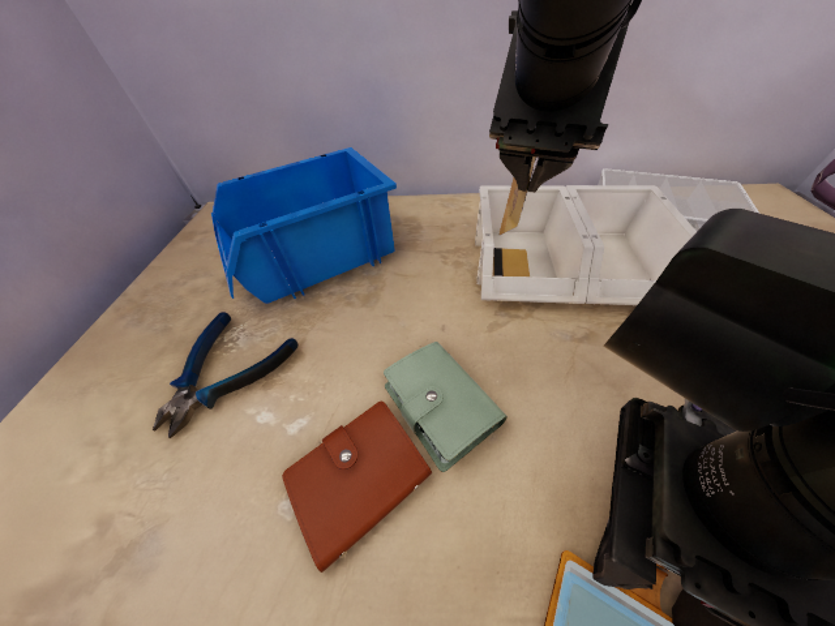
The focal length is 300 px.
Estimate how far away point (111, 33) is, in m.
0.428
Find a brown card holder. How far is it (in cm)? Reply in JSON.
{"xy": [375, 447], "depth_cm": 25.9}
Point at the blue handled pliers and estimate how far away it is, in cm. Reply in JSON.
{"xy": [182, 401], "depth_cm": 30.5}
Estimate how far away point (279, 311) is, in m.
0.399
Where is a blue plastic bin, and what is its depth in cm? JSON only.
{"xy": [315, 222], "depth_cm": 36.6}
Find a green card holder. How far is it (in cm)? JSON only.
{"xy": [418, 394], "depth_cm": 27.8}
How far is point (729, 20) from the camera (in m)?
0.400
